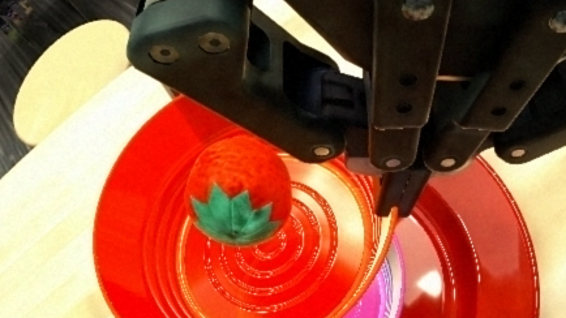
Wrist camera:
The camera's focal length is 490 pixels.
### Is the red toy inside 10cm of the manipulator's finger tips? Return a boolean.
true

